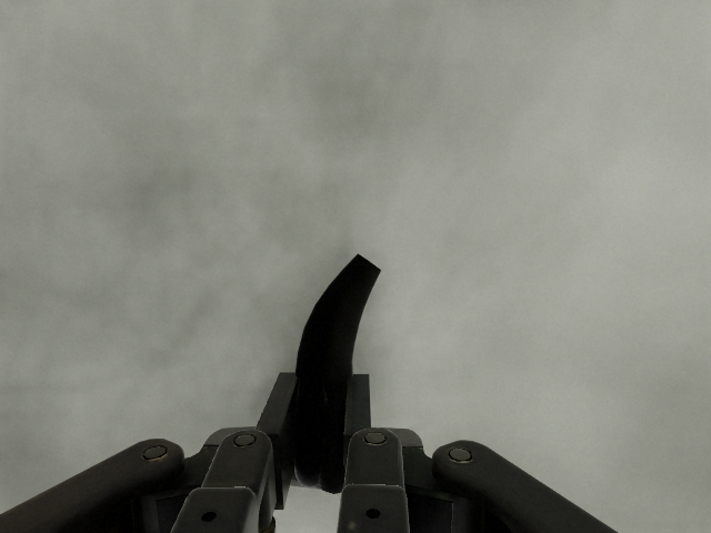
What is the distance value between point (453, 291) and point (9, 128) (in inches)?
6.74

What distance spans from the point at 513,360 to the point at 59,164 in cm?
18.3

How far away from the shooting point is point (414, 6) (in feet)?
0.539

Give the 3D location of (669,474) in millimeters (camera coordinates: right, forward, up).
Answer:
(123, 197, -82)

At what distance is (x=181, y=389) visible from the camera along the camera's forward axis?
0.201 metres

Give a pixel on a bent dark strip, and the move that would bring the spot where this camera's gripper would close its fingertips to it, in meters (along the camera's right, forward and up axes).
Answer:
[330, 349], offset (0.002, -0.010, 0.019)

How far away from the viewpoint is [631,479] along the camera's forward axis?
0.199 m

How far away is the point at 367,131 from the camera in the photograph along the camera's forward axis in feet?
0.571

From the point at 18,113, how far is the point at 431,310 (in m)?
0.165

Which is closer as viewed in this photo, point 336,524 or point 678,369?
point 678,369

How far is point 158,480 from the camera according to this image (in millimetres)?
104

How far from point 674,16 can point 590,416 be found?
0.142 metres

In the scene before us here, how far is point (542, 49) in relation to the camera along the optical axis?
0.165 meters

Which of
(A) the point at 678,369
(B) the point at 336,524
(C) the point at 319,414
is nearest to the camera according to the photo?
(C) the point at 319,414

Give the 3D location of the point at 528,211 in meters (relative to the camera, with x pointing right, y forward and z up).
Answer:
(0.061, 0.177, 0.019)

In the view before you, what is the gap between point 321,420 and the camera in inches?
5.62

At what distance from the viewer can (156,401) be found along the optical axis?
0.202 metres

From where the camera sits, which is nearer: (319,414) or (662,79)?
(319,414)
